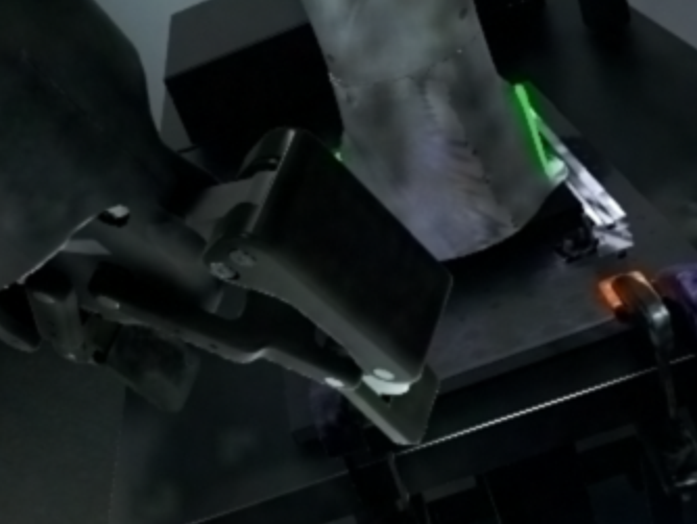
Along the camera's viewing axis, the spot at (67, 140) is 19.7cm out.
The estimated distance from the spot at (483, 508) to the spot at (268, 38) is 107.1cm.
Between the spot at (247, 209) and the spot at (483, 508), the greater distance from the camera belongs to the spot at (483, 508).
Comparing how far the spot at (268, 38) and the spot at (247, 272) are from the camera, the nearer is the spot at (247, 272).
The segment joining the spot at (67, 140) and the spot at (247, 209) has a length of 3.8cm.
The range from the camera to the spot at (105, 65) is 20.7cm.
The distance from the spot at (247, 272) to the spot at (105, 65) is 5.1cm.
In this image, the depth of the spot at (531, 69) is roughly 115.7cm.
